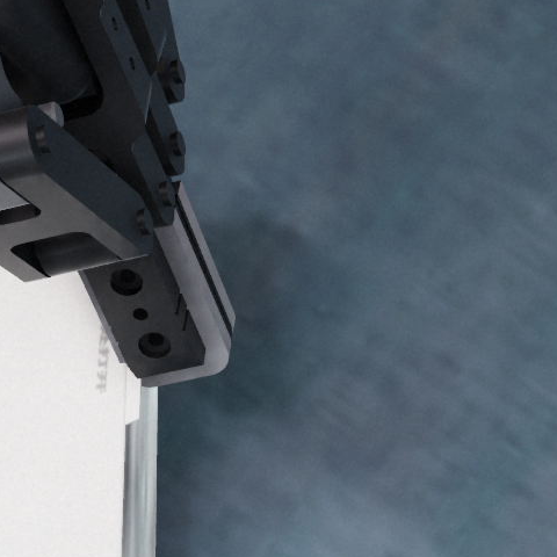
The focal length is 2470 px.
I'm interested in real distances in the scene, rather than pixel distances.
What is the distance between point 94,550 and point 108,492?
0.039 feet

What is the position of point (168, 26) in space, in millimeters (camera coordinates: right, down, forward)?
(-22, -51, 497)

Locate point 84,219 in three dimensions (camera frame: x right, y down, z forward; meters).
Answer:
(-0.034, -0.010, 0.428)

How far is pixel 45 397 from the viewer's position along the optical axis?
49.5 cm

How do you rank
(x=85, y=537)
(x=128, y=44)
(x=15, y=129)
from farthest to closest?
(x=85, y=537)
(x=128, y=44)
(x=15, y=129)

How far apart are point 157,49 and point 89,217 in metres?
0.05

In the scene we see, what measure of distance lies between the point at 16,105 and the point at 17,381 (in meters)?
0.09

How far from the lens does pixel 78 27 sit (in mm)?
437

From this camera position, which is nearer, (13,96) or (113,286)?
(13,96)

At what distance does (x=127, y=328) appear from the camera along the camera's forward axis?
481 mm

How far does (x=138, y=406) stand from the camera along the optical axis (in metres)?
0.49

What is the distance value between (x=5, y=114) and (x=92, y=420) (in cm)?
10.3

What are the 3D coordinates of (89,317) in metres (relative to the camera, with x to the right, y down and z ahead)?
(-0.038, 0.008, 0.500)

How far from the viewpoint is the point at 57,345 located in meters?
0.50

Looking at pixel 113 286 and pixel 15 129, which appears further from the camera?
pixel 113 286

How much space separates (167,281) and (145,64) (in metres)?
0.04

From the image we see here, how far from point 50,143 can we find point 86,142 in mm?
47

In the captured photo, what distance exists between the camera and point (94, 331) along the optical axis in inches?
19.64

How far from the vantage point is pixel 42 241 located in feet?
1.47

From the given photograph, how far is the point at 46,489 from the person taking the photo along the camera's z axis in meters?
0.49

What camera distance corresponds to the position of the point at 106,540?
1.578ft

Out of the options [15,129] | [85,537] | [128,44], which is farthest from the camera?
[85,537]

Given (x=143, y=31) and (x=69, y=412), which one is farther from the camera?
(x=69, y=412)
